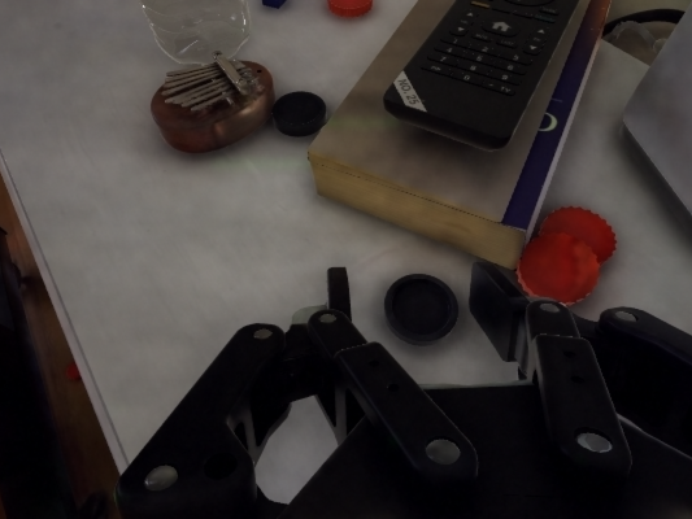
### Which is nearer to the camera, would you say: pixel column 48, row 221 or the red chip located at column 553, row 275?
The red chip located at column 553, row 275.

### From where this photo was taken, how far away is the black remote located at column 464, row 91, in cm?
18.4 cm.

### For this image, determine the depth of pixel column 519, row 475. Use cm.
7.6 cm.

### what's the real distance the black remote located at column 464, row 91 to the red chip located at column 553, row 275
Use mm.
88 mm.

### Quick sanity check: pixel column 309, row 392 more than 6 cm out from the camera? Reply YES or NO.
YES.

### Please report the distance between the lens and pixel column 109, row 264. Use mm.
204 mm.

